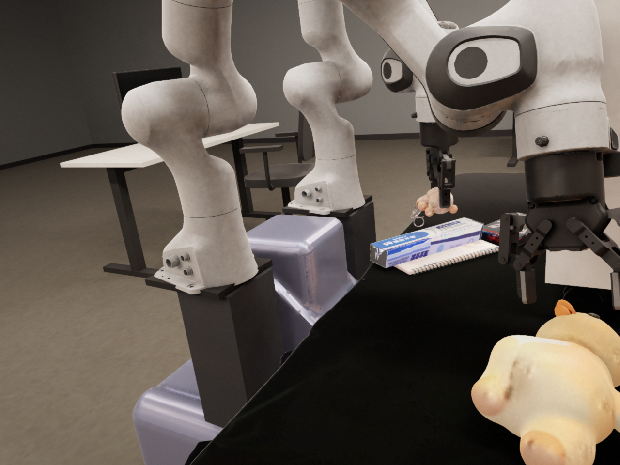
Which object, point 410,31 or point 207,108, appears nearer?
point 410,31

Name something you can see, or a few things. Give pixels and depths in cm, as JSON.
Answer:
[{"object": "plush keychain", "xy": [428, 201], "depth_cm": 100.5}, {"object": "white spiral sketchbook", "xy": [420, 266], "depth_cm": 94.2}]

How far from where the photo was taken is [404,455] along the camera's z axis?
0.517m

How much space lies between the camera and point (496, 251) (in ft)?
3.245

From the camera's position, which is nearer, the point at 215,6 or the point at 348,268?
the point at 215,6

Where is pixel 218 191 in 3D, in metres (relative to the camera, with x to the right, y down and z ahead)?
(-0.169, -0.076, 0.913)

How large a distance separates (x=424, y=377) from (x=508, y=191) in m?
0.892

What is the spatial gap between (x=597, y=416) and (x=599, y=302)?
0.977ft

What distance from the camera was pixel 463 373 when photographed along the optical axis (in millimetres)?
634

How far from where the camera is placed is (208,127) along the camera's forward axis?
889 mm

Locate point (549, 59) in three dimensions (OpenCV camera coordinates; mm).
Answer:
(239, -173, 496)

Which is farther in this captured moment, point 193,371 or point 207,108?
point 193,371

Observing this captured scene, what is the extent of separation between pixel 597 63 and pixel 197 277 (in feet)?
2.394

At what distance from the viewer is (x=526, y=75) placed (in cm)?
49.6

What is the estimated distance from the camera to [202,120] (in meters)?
0.871

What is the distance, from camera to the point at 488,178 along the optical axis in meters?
1.528

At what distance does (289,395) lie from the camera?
0.632 m

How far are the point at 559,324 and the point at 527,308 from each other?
20.9 cm
